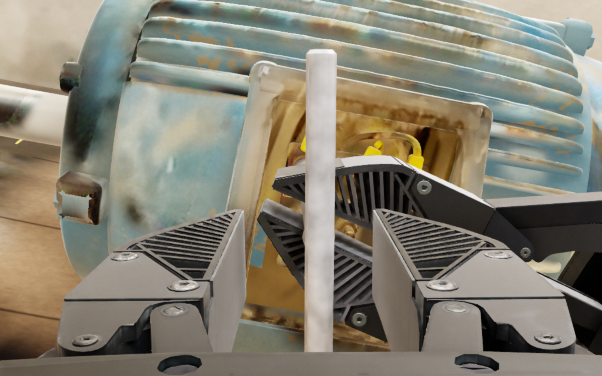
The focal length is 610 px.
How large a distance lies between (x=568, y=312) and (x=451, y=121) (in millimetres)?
245

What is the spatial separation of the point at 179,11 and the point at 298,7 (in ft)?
0.253

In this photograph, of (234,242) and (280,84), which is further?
(280,84)

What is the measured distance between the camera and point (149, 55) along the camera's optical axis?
384 mm

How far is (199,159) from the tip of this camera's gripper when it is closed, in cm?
19.1

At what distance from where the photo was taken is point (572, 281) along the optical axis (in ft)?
0.783

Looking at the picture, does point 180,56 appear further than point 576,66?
No

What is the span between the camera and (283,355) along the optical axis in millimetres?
51

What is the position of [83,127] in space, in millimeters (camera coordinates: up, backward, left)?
(38, -380, 137)

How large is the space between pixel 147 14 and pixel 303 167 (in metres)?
0.243

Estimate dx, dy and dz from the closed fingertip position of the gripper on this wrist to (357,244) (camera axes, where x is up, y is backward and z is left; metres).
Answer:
(-0.002, -0.050, -0.019)

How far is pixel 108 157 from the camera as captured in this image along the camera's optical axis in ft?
1.249

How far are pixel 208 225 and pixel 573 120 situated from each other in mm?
294

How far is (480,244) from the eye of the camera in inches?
5.38

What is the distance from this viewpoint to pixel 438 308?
3.91 inches

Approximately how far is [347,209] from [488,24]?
0.256 m

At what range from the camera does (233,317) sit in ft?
0.483

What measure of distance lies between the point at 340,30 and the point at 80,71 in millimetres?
166

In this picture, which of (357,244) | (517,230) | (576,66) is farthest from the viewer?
(576,66)

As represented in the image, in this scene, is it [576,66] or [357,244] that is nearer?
[357,244]

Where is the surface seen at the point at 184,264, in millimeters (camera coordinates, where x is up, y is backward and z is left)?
(-16, -127, 25)

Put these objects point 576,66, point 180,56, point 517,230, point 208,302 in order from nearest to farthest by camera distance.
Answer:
point 208,302 → point 517,230 → point 180,56 → point 576,66

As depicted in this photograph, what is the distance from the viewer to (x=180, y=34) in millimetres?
383

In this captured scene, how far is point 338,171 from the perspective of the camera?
8.00 inches

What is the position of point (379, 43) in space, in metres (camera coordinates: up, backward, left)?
(0.092, -0.387, -0.050)

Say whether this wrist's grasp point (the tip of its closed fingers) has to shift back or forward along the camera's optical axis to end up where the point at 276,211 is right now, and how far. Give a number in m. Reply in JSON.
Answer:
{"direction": "forward", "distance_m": 0.039}

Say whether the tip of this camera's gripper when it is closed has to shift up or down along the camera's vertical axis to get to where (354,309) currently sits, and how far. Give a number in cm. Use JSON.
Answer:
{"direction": "down", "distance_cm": 2.4}
